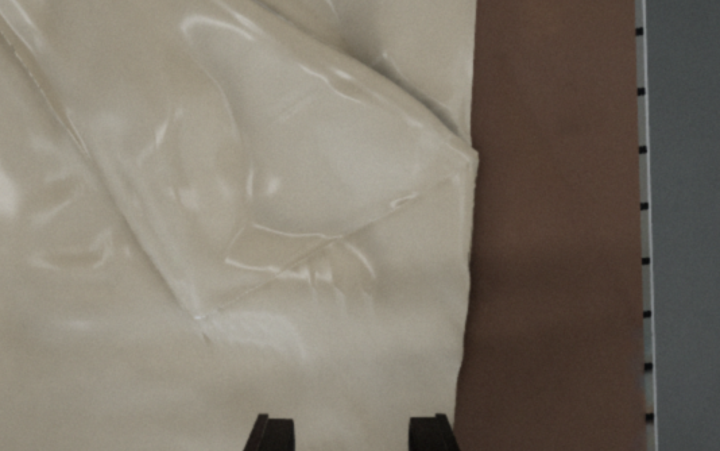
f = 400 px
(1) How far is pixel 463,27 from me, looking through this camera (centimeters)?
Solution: Looks like 26 cm.
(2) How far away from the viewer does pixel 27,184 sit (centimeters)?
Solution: 27 cm, roughly.
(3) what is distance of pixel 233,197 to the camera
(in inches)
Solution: 11 in or so.
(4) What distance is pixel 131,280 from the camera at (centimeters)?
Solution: 28 cm or so.
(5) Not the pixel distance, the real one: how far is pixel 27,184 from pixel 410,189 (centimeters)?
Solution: The distance is about 27 cm.
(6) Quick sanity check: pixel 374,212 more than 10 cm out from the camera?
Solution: Yes
